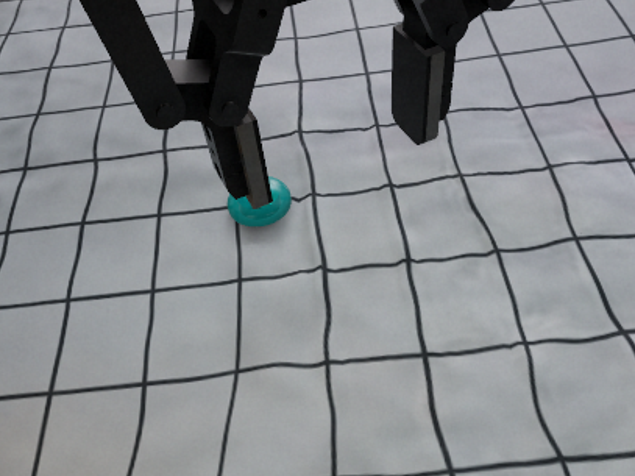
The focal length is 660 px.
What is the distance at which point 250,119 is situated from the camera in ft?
0.655

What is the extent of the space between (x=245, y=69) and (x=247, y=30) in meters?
0.015

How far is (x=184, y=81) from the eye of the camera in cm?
18.6

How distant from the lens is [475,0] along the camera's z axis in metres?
0.213

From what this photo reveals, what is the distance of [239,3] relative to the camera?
169 millimetres

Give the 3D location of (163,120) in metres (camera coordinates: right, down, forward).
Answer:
(-0.043, -0.032, 0.182)

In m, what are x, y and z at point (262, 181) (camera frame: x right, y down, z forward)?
(-0.018, -0.018, 0.217)

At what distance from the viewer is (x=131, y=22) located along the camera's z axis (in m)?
0.163

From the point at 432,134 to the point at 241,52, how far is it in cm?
8.7

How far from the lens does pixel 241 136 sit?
0.659 ft

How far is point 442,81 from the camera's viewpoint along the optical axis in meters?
0.223

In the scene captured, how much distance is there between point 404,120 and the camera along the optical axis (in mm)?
245

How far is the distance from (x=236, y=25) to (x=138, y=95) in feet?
0.105

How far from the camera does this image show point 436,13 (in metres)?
0.202

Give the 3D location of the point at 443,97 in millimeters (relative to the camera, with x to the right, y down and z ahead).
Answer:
(44, -49, 234)
